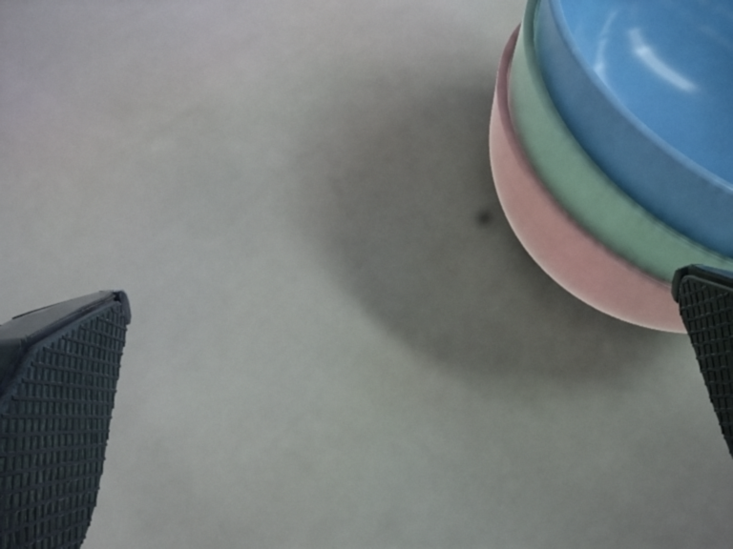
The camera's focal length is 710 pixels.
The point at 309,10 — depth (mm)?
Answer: Maybe 303 millimeters.
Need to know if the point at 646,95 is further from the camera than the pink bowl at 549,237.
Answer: yes
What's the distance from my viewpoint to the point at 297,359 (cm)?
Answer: Roughly 22.5 centimeters from the viewpoint.
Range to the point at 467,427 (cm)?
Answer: That's 22.4 centimeters.
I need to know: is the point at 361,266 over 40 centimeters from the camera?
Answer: no
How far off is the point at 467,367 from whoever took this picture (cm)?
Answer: It's about 23.4 centimeters away.
